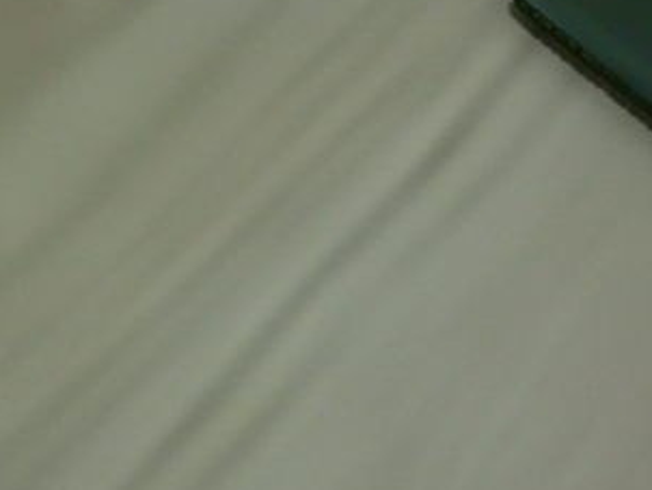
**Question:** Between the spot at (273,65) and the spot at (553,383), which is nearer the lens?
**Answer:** The spot at (553,383).

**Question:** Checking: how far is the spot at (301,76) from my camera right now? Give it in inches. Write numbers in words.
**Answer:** Nine inches.

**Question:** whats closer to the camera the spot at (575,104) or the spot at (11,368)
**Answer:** The spot at (11,368).

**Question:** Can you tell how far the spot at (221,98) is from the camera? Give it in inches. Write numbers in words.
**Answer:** Eight inches.

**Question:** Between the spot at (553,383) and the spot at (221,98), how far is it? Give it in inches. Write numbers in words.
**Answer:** Three inches.

